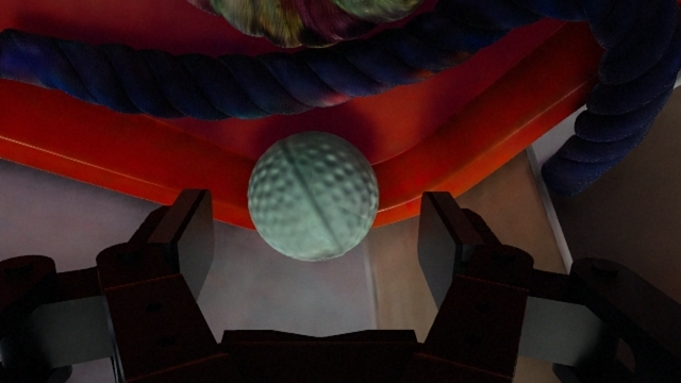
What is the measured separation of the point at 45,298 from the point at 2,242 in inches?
2.25

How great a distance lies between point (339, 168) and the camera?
0.496 ft

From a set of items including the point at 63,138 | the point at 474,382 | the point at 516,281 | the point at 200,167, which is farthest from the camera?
the point at 200,167

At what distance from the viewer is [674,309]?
0.094m

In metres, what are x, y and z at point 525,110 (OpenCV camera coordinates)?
(0.052, -0.023, 0.154)

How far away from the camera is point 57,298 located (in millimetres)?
101

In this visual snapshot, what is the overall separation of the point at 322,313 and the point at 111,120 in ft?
0.315

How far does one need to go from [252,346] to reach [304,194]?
2.71 inches

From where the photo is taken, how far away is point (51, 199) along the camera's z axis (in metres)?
0.158

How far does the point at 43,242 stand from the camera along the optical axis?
0.492ft

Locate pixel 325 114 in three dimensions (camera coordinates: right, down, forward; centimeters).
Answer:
(-0.5, -2.4, 16.7)

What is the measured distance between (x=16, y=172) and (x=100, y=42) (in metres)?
0.048

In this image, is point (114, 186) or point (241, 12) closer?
point (241, 12)

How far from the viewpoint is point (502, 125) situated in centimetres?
15.9

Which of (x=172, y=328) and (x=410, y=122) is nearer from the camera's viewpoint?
(x=172, y=328)

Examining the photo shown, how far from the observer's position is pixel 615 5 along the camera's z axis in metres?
0.108

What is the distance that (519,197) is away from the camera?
0.166 meters

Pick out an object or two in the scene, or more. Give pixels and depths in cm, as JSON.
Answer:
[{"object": "dark blue rope", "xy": [137, 85], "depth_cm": 13.3}, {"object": "green ball", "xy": [314, 195], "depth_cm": 14.8}]
